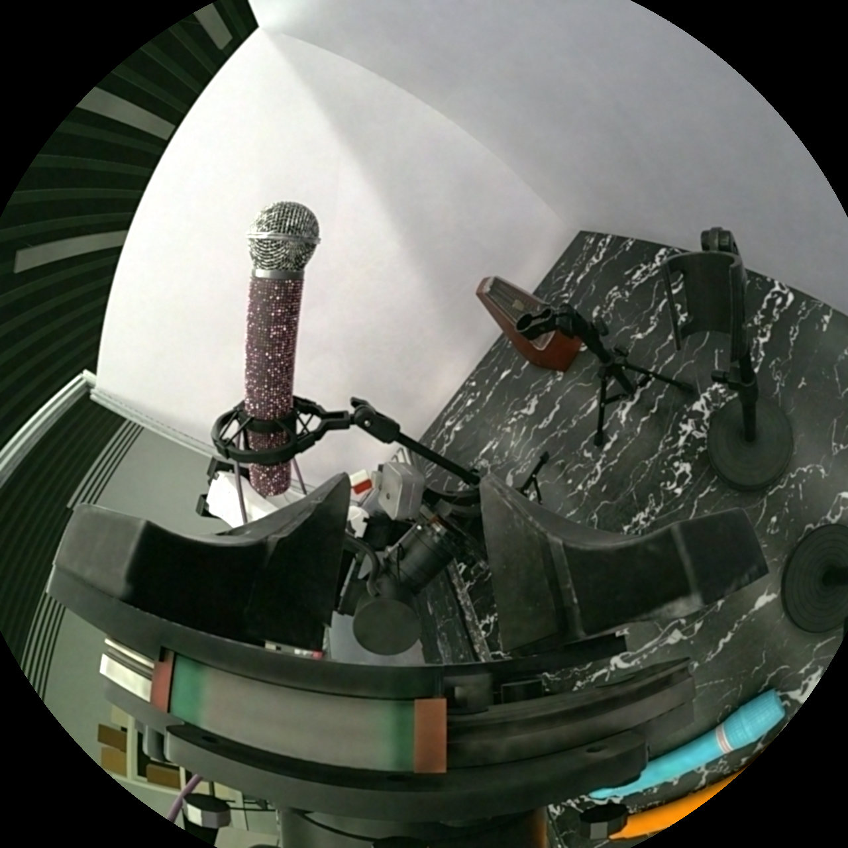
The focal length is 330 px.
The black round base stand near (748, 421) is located 0.319 meters from the end effector's fingertips.
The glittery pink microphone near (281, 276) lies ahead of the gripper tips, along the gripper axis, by 0.110 meters.
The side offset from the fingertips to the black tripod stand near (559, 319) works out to 0.142 meters to the right.
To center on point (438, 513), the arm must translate right.
